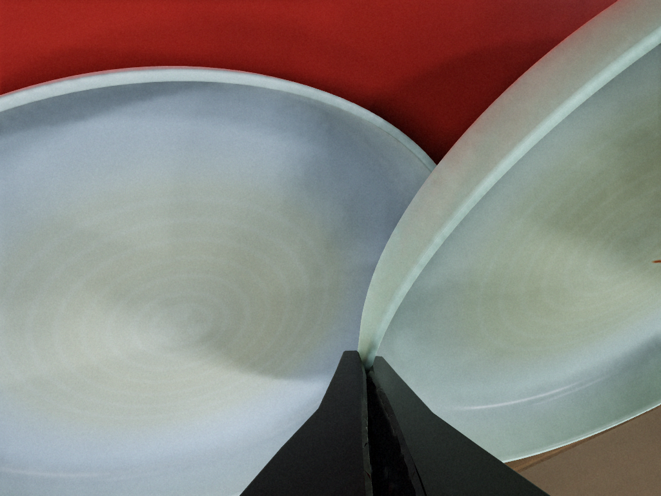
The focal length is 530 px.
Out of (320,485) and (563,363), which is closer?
(320,485)

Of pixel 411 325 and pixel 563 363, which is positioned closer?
pixel 411 325

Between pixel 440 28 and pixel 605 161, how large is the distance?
53 millimetres

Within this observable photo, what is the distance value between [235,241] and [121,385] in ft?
0.223

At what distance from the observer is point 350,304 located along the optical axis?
0.192m

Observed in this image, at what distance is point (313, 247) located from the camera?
0.166 metres

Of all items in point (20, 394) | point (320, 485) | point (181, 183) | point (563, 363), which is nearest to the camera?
point (320, 485)

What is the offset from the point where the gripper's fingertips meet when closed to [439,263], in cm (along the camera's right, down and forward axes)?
(1.9, -2.6, 0.3)

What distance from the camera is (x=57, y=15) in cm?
10.5

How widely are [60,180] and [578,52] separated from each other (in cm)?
11.0

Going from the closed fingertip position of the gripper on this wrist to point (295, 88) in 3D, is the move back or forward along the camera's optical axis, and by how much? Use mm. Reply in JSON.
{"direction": "back", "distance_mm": 18}

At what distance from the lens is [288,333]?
0.624 ft

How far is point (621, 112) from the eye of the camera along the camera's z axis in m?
0.112

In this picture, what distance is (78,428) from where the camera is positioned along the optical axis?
184mm

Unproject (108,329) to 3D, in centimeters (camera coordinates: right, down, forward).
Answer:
(-6.7, 2.4, 15.8)

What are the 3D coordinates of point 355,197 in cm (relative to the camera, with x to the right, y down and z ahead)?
(0.8, -1.5, 15.9)

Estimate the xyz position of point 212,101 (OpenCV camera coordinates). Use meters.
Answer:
(-0.028, -0.034, 0.123)

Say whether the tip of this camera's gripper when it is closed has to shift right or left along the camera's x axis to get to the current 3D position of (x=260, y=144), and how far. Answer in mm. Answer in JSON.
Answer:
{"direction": "left", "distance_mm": 25}

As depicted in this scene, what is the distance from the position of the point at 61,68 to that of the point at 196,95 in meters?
0.028

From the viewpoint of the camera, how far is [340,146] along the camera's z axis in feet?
0.474

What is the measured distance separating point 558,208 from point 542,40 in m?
0.054

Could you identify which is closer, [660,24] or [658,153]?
[660,24]

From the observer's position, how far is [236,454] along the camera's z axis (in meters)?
0.224

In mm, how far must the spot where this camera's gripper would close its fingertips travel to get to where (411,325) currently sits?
26

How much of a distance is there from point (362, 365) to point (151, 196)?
0.069 metres

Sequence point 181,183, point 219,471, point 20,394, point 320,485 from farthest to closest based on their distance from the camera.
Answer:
point 219,471 → point 20,394 → point 181,183 → point 320,485

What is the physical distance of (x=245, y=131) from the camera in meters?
0.131
